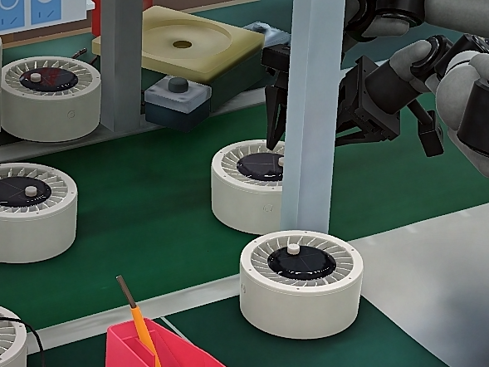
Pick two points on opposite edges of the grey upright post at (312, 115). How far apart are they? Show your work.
Real span ≈ 5.9 cm
Edges: (286, 114), (336, 117)
Apparent span = √((336 - 286)² + (117 - 114)²) = 50 px
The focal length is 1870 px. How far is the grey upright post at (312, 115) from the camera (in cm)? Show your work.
Depth = focal length × real span / apparent span = 1870 × 5.9 / 50 = 220.7 cm
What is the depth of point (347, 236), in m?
2.361
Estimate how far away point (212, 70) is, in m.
2.621
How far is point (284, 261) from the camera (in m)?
2.149
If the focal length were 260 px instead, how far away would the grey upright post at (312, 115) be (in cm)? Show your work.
Depth = focal length × real span / apparent span = 260 × 5.9 / 50 = 30.7 cm
